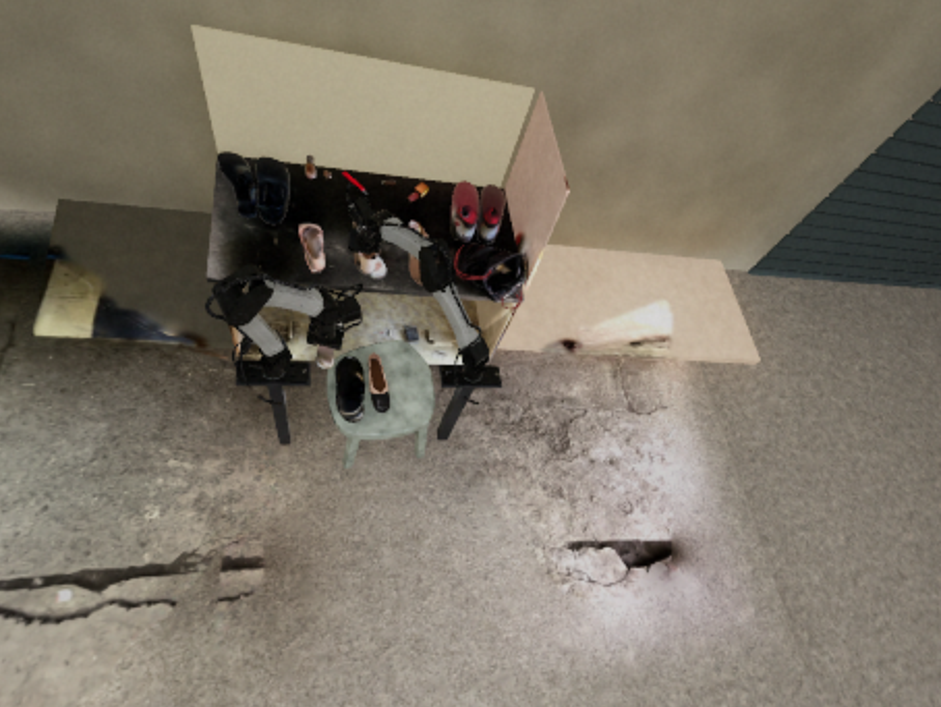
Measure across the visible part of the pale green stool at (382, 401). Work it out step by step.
Real size ~ 36.9 cm
Edge pixels: (329, 409), (435, 394)
Apparent size = sqrt((435 - 329)**2 + (409 - 394)**2) = 107 px
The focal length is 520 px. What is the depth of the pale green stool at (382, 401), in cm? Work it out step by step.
Distance = focal length * real size / apparent size = 520 * 36.9 / 107 = 179.3 cm
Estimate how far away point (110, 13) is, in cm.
160.0
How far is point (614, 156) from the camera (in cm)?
233.1
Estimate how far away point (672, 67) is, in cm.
199.1
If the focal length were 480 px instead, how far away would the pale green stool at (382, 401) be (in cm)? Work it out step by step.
Distance = focal length * real size / apparent size = 480 * 36.9 / 107 = 165.5 cm
